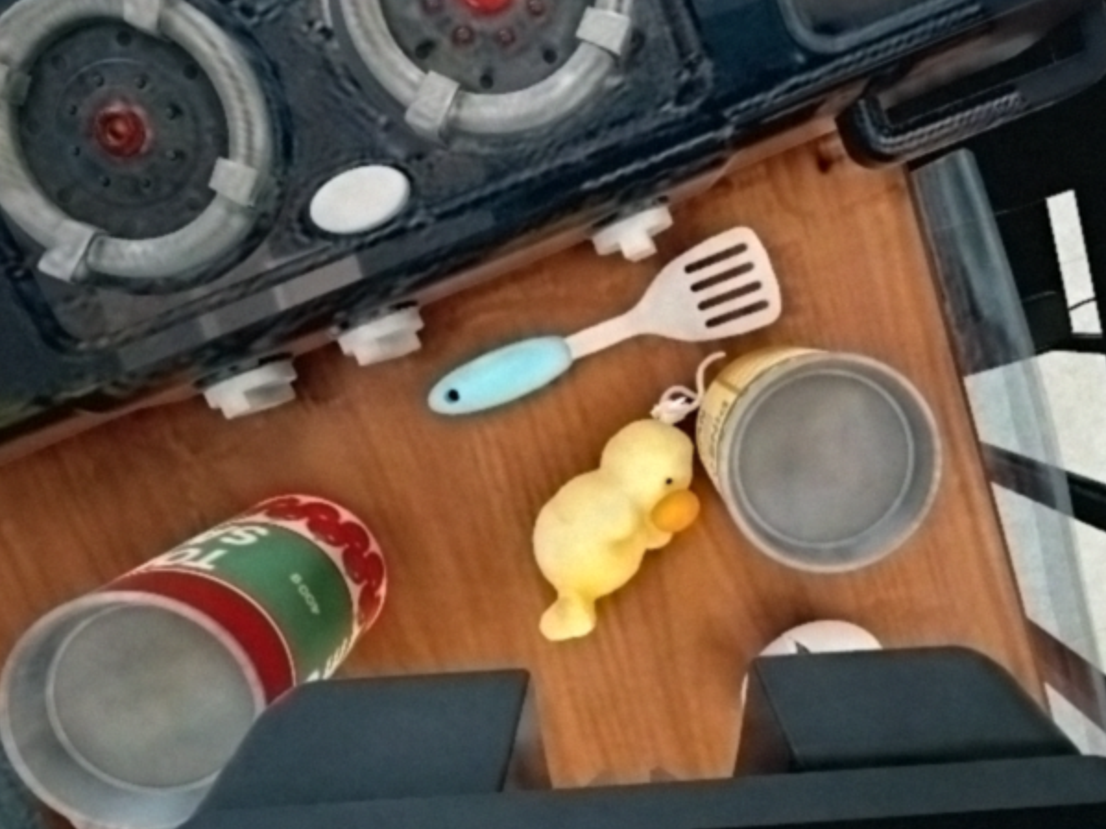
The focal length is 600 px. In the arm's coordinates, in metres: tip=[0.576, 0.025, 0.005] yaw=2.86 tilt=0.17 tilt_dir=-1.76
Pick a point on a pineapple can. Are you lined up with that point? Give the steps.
Pineapple can: at (861, 449)
Where the gripper would land: (625, 592)
Gap right in the image ≈ 0.073 m
Gap up in the image ≈ 0.066 m
Image right, in the arm's axes = (cos(yaw), sin(yaw)) = (cos(2.86), sin(2.86)) = (-0.961, 0.278)
Image up, in the arm's axes = (-sin(yaw), cos(yaw)) = (-0.278, -0.961)
Move = gap right * image right + gap up * image up = 0.073 * (-0.961, 0.278) + 0.066 * (-0.278, -0.961) = (-0.089, -0.043) m
New position = tip + move = (0.576, 0.025) + (-0.089, -0.043) = (0.487, -0.018) m
Length of the move = sqrt((-0.089)^2 + (-0.043)^2) = 0.099 m
Lined up (within 0.02 m)? 0.099 >= 0.02, so no
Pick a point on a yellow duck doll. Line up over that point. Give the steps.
Yellow duck doll: at (586, 528)
Where the gripper would land: (625, 592)
Gap right in the image ≈ -0.012 m
Gap up in the image ≈ 0.041 m
Image right, in the arm's axes = (cos(yaw), sin(yaw)) = (cos(2.86), sin(2.86)) = (-0.961, 0.278)
Image up, in the arm's axes = (-sin(yaw), cos(yaw)) = (-0.278, -0.961)
Move = gap right * image right + gap up * image up = -0.012 * (-0.961, 0.278) + 0.041 * (-0.278, -0.961) = (0.000, -0.043) m
New position = tip + move = (0.576, 0.025) + (0.000, -0.043) = (0.576, -0.018) m
Length of the move = sqrt(0.000^2 + (-0.043)^2) = 0.043 m
Lined up before moving (within 0.02 m)? 0.043 >= 0.02, so no
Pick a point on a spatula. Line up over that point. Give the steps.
Spatula: at (492, 384)
Where the gripper would land: (625, 592)
Gap right in the image ≈ -0.044 m
Gap up in the image ≈ 0.085 m
Image right, in the arm's axes = (cos(yaw), sin(yaw)) = (cos(2.86), sin(2.86)) = (-0.961, 0.278)
Image up, in the arm's axes = (-sin(yaw), cos(yaw)) = (-0.278, -0.961)
Move = gap right * image right + gap up * image up = -0.044 * (-0.961, 0.278) + 0.085 * (-0.278, -0.961) = (0.019, -0.094) m
New position = tip + move = (0.576, 0.025) + (0.019, -0.094) = (0.595, -0.069) m
Length of the move = sqrt(0.019^2 + (-0.094)^2) = 0.096 m
Lined up before moving (within 0.02 m)? 0.096 >= 0.02, so no
